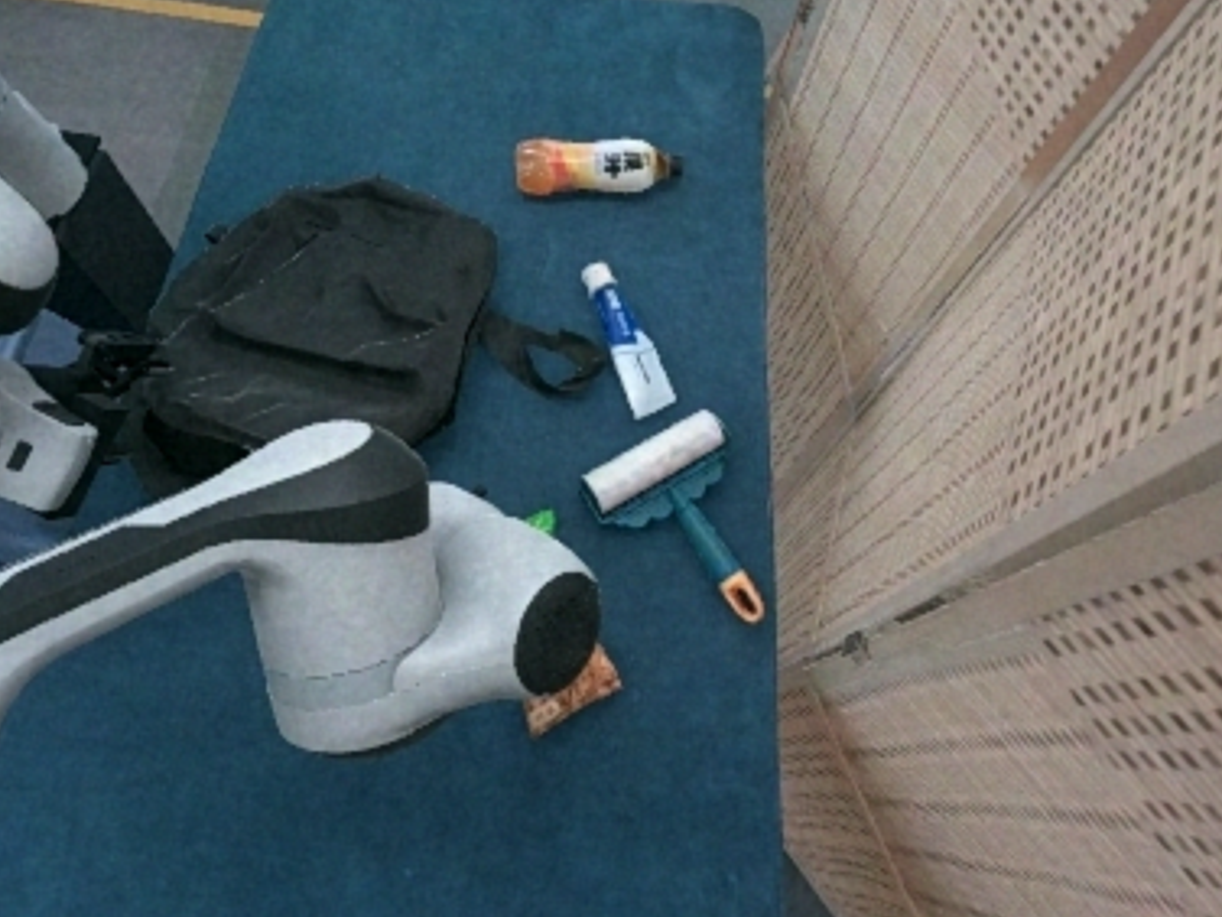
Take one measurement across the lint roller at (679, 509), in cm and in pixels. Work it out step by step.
Actual size ≈ 20.3 cm
Opposite edges: (642, 442), (737, 614)
Size in pixels = √((737 − 642)² + (614 − 442)²) = 196 px
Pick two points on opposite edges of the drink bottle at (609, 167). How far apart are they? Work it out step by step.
Actual size ≈ 19.1 cm
Opposite edges: (517, 167), (668, 167)
Size in pixels = 668 − 517 = 151 px
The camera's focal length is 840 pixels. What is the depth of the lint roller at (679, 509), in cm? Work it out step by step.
Depth = focal length × actual size ÷ size in pixels = 840 × 20.3 ÷ 196 = 87.0 cm
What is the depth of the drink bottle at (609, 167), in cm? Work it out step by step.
Depth = focal length × actual size ÷ size in pixels = 840 × 19.1 ÷ 151 = 106.3 cm
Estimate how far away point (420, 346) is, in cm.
87.6
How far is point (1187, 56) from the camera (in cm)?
58.7
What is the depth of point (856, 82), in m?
1.077
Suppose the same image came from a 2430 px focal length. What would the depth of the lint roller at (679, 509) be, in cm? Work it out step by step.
Depth = focal length × actual size ÷ size in pixels = 2430 × 20.3 ÷ 196 = 251.7 cm
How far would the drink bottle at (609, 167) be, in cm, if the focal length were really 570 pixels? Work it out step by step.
Depth = focal length × actual size ÷ size in pixels = 570 × 19.1 ÷ 151 = 72.1 cm
